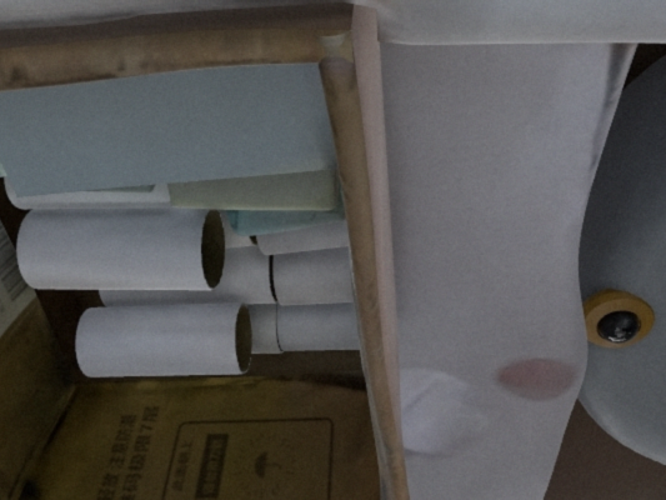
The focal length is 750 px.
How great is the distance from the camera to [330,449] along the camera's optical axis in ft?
1.431

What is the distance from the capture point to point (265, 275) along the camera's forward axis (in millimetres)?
454

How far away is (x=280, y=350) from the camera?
0.506m

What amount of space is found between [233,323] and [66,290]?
0.155 metres

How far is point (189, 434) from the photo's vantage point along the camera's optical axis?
0.456m

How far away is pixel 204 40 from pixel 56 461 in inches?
13.45

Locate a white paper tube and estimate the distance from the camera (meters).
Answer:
(149, 333), 0.450 meters

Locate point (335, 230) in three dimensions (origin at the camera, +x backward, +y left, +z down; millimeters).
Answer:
(-424, -1, -11)

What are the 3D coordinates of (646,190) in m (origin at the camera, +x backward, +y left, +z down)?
(-0.682, -0.285, -0.054)

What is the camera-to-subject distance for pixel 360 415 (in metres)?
0.451

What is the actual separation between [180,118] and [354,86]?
0.107 meters

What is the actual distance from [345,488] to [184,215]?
175 mm

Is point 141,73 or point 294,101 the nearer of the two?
point 141,73

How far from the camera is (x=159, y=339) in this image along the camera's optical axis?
448 mm

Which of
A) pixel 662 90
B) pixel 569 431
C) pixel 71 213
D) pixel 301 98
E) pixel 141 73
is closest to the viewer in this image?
pixel 141 73

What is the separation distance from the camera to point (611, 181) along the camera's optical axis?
0.730 metres

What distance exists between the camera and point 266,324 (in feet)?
1.585

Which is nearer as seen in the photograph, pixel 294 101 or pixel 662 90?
pixel 294 101
